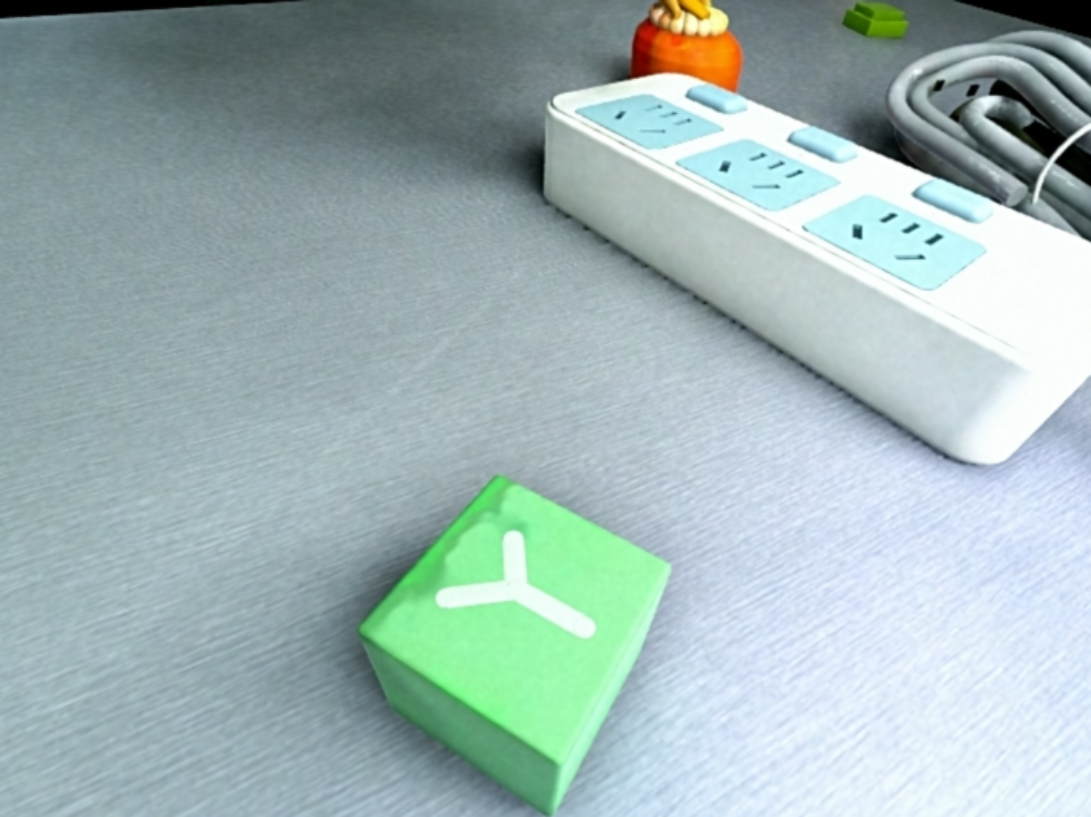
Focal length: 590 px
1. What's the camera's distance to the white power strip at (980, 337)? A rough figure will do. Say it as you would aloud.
Five inches.
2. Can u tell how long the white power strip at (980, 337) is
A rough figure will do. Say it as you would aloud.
Six inches.
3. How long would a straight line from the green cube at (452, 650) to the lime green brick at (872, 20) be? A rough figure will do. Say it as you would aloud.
Twenty inches.
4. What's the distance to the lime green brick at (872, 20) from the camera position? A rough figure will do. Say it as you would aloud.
Sixteen inches.
